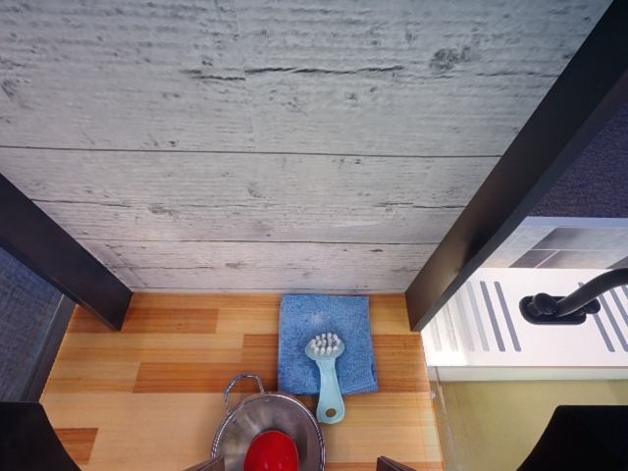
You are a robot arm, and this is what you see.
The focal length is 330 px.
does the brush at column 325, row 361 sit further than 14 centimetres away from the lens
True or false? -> true
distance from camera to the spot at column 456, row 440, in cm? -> 40.7 centimetres
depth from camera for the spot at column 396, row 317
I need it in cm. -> 38.1 centimetres
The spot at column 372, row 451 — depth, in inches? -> 12.3 inches
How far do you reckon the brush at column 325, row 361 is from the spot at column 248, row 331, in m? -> 0.092 metres
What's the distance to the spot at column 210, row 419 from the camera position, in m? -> 0.320 metres
